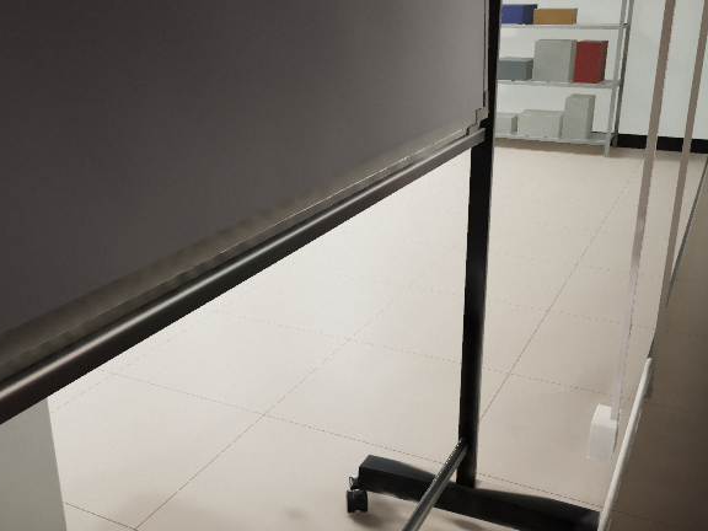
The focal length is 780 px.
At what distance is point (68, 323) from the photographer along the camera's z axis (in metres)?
0.578

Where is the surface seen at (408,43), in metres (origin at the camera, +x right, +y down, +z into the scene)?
(0.079, -0.320, 1.129)

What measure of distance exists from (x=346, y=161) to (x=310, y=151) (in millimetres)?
96

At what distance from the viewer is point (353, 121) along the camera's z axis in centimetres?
99.1

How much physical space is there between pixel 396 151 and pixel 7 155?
682 mm

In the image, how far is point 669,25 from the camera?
137.1 centimetres

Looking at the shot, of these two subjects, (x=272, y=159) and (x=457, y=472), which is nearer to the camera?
(x=272, y=159)

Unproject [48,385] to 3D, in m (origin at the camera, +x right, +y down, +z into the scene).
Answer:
(-0.233, 0.091, 0.582)

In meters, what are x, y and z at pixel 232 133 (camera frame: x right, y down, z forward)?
(-0.118, -0.129, 0.752)

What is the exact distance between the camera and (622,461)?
1.949 m

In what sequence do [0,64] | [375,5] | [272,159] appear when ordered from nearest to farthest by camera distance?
[0,64] → [272,159] → [375,5]

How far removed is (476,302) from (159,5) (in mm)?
1171

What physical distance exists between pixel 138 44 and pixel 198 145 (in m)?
0.114

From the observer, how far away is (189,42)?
0.678m

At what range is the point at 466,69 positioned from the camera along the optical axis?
1379 mm

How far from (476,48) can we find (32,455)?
1120 millimetres

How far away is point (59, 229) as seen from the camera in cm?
56.4

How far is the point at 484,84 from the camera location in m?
1.480

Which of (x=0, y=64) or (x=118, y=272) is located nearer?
(x=0, y=64)

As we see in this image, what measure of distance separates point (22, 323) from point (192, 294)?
21.1 cm

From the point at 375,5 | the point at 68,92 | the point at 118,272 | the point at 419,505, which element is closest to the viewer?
the point at 68,92

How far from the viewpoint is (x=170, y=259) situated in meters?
0.681

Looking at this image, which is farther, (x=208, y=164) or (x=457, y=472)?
(x=457, y=472)
